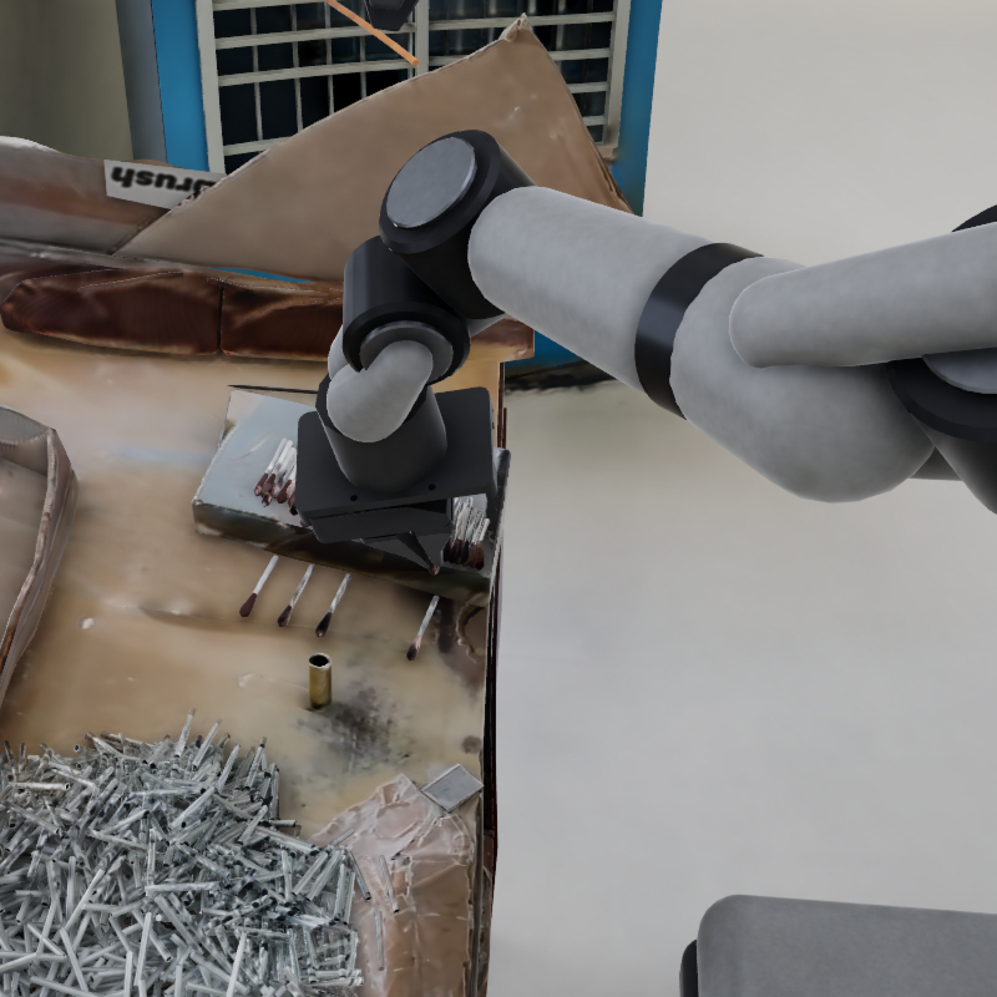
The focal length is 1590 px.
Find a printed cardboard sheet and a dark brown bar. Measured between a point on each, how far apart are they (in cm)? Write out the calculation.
Printed cardboard sheet: pixel (11, 176), depth ≈ 114.7 cm
Dark brown bar: pixel (288, 323), depth ≈ 113.5 cm
Difference in the image plane ≈ 22.8 cm
Depth difference = 114.7 - 113.5 = 1.2 cm
Distance = sqrt(difference in the image plane^2 + depth difference^2) = sqrt(22.8^2 + 1.2^2) = 22.8 cm
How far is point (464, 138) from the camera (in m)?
0.675
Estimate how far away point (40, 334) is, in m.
1.155
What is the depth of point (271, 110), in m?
2.146
